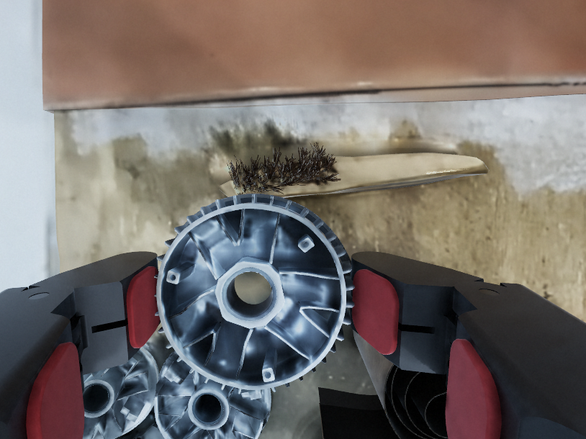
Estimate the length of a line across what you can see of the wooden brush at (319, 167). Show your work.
True size ≈ 19.2 cm
Edge pixels: (230, 175), (470, 156)
Size in the image = √((470 - 230)² + (175 - 156)²) = 241 px
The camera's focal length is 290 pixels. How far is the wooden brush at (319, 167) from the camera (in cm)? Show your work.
Distance = focal length × true size / size in the image = 290 × 19.2 / 241 = 23.1 cm
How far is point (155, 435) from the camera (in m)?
0.282
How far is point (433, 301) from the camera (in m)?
0.116
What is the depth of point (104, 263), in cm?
14.7
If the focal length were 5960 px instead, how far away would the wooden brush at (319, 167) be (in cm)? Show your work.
Distance = focal length × true size / size in the image = 5960 × 19.2 / 241 = 474.8 cm
